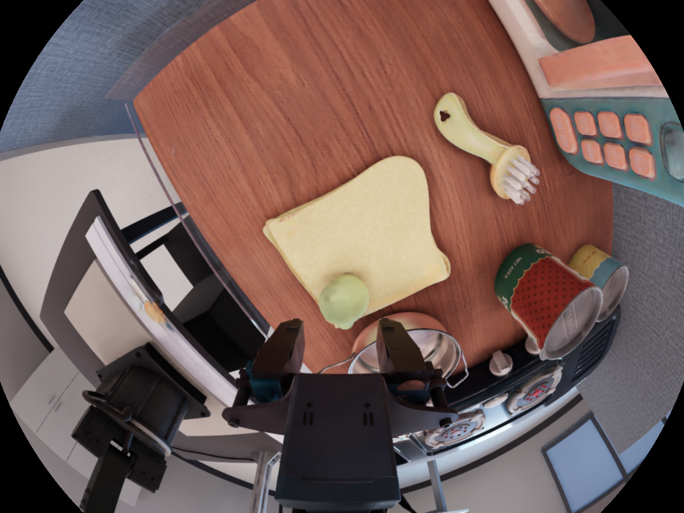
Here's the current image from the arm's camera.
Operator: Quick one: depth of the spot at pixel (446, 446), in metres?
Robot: ~0.260 metres
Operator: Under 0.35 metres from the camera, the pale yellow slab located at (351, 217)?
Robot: yes
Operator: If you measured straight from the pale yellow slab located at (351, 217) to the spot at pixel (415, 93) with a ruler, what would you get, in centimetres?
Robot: ~9.6 centimetres
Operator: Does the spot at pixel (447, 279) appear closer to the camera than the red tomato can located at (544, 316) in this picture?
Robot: no
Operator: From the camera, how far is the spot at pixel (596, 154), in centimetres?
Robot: ~9.9 centimetres
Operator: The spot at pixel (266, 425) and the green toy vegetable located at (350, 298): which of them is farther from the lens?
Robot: the green toy vegetable located at (350, 298)
